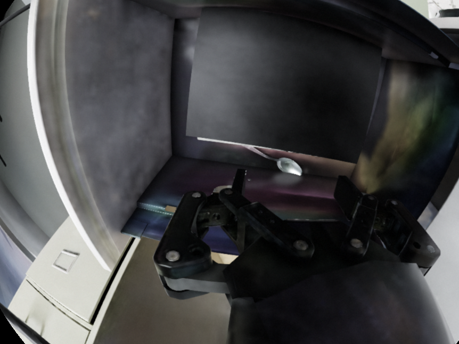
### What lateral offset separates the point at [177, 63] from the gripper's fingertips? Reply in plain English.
18.6 centimeters to the left.

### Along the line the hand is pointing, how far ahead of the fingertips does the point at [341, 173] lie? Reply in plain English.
Approx. 24.4 centimeters.

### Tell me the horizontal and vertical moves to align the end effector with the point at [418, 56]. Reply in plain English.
Correction is 21.1 centimeters to the right and 16.0 centimeters up.

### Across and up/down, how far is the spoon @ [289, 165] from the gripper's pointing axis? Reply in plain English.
In the end effector's frame, pointing the fingers straight at the spoon @ [289, 165] calls for a shift of 4.1 centimeters to the right and 8.1 centimeters down.

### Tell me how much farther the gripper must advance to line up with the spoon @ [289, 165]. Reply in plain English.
23.7 centimeters along the approach axis.

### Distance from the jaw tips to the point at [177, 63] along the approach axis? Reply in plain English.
Approximately 20.5 centimeters.

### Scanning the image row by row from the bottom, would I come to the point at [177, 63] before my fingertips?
No.

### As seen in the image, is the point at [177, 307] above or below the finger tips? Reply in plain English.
In the image, the point at [177, 307] is below the finger tips.

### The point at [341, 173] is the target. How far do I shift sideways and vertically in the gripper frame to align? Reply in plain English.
In the gripper's own frame, pointing the fingers straight at the point at [341, 173] calls for a shift of 17.4 centimeters to the right and 10.0 centimeters down.

